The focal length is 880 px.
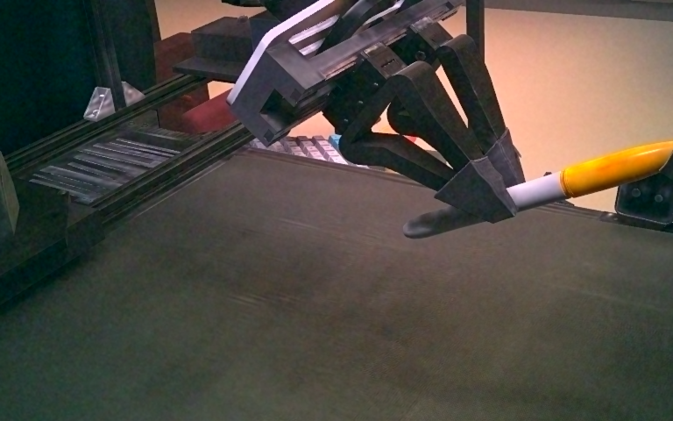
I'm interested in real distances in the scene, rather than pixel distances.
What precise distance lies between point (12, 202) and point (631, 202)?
489 millimetres

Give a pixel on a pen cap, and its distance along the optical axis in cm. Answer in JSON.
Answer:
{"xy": [589, 181], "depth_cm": 36.6}

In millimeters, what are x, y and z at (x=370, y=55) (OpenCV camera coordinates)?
(14, -65, 369)

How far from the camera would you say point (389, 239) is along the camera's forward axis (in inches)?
28.48

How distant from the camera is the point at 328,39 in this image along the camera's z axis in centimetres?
37.7

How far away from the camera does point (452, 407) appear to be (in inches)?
21.05

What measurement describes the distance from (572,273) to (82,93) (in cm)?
61.2

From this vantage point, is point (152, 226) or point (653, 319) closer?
point (653, 319)

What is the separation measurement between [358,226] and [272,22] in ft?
1.204

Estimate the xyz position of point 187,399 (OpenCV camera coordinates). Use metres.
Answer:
(-0.095, 0.120, 0.562)

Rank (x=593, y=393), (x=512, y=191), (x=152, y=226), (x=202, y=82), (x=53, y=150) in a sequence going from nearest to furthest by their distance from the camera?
(x=512, y=191) < (x=593, y=393) < (x=152, y=226) < (x=53, y=150) < (x=202, y=82)

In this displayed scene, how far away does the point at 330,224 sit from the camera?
2.476 ft

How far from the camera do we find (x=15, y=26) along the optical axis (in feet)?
3.013

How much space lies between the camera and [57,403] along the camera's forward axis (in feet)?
1.869

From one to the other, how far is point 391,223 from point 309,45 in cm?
37.0

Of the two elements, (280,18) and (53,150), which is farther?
(53,150)

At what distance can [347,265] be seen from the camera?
69.3cm

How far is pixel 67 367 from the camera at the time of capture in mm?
604
